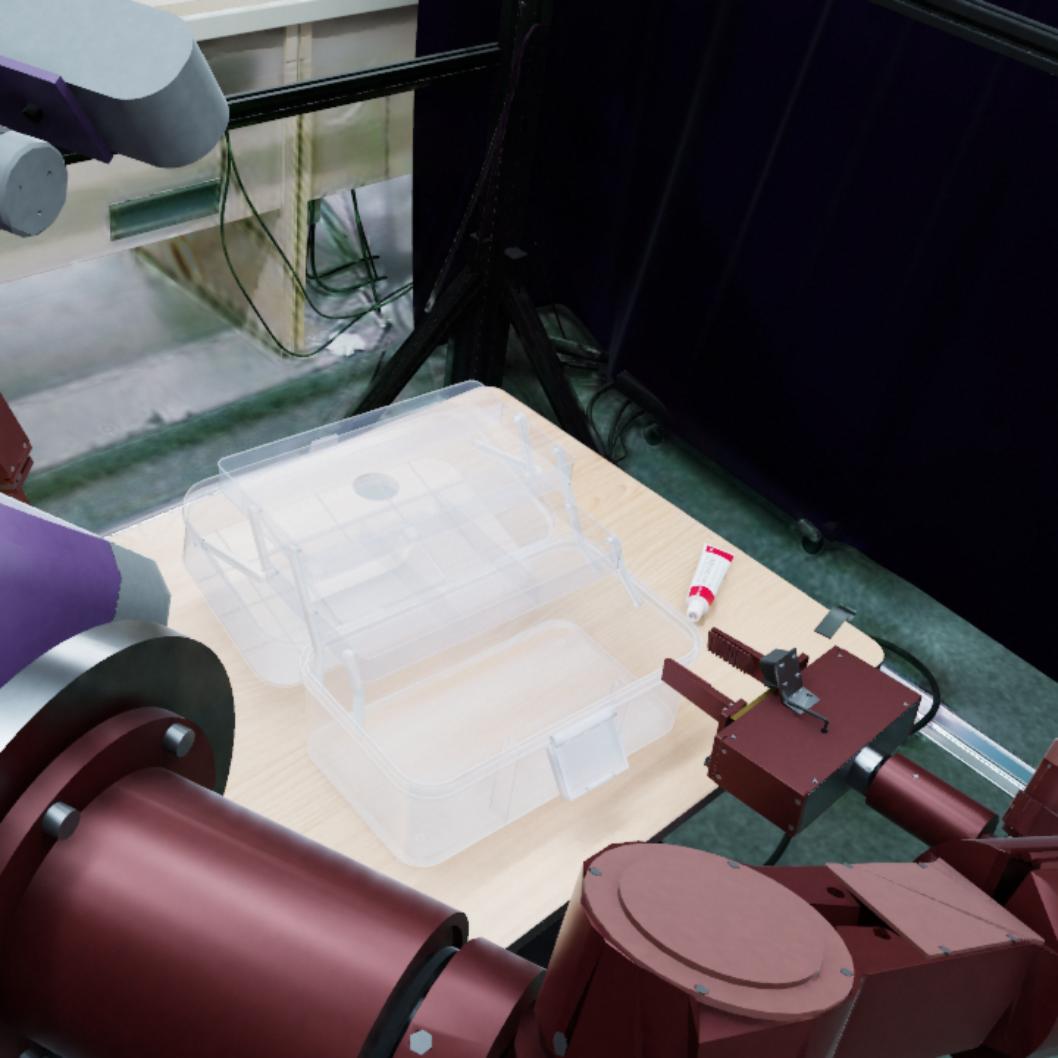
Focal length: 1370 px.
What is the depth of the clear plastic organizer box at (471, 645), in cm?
121.8
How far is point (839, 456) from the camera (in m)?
2.363
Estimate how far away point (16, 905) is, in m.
0.413
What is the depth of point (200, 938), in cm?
40.4
